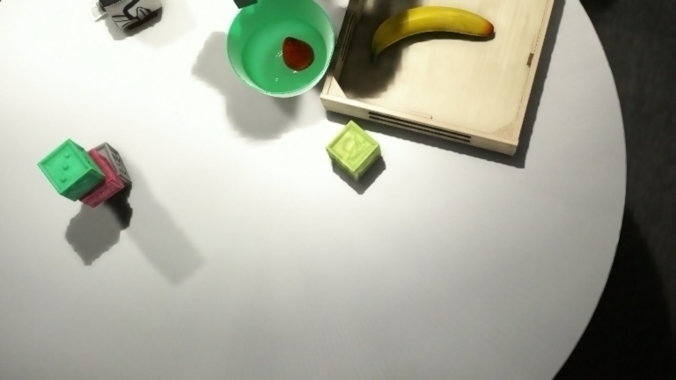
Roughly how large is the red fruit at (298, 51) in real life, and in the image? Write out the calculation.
Real size ≈ 4.5 cm
Opposite edges: (298, 39), (298, 71)
Size in the image = 71 − 39 = 32 px
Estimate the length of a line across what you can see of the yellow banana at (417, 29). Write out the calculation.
Real size ≈ 15.6 cm
Opposite edges: (372, 40), (478, 15)
Size in the image = √((478 − 372)² + (40 − 15)²) = 109 px
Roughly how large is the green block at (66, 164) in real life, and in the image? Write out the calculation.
Real size ≈ 7.4 cm
Opposite edges: (54, 149), (87, 191)
Size in the image = √((87 − 54)² + (191 − 149)²) = 53 px
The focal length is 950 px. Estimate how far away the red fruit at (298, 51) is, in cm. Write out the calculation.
Distance from the camera = focal length × real size ÷ size in the image = 950 × 4.5 ÷ 32 = 133.6 cm
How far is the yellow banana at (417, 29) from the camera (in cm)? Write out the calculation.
Distance from the camera = focal length × real size ÷ size in the image = 950 × 15.6 ÷ 109 = 136.0 cm
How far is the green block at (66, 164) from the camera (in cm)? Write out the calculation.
Distance from the camera = focal length × real size ÷ size in the image = 950 × 7.4 ÷ 53 = 132.6 cm
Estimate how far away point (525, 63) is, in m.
1.357
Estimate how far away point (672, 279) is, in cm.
198.3
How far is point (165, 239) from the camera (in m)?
1.356
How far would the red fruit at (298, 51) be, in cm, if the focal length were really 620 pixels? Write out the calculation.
Distance from the camera = focal length × real size ÷ size in the image = 620 × 4.5 ÷ 32 = 87.2 cm
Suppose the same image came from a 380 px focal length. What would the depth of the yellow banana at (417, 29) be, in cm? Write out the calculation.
Distance from the camera = focal length × real size ÷ size in the image = 380 × 15.6 ÷ 109 = 54.4 cm
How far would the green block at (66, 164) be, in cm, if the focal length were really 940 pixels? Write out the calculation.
Distance from the camera = focal length × real size ÷ size in the image = 940 × 7.4 ÷ 53 = 131.2 cm
